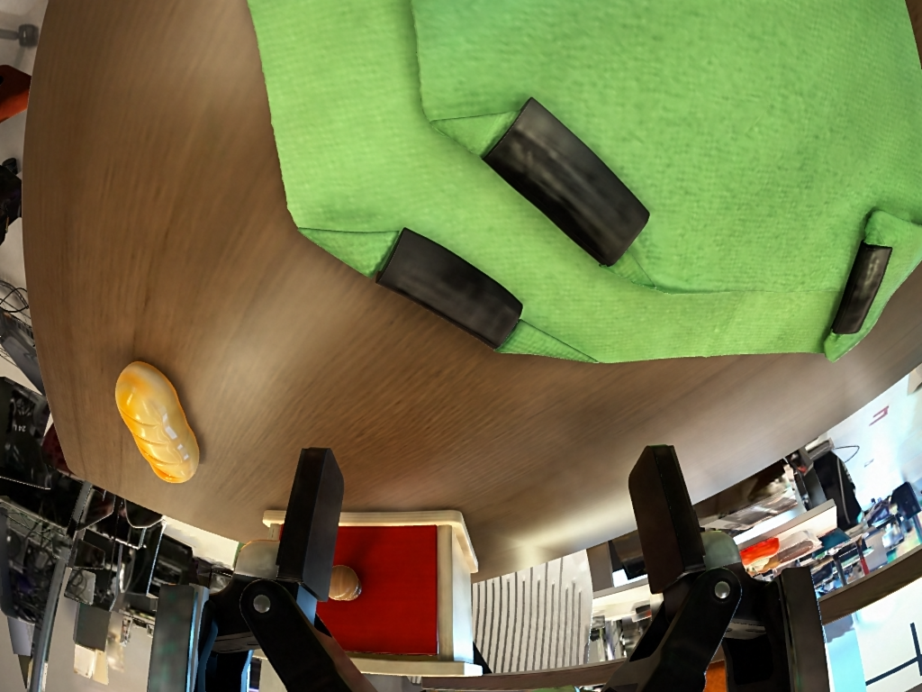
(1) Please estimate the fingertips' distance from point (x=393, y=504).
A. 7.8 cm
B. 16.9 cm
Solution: B. 16.9 cm
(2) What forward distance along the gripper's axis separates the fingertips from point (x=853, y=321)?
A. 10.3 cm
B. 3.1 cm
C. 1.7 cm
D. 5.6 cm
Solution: B. 3.1 cm
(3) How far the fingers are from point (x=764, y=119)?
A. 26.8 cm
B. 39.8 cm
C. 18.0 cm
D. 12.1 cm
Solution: D. 12.1 cm
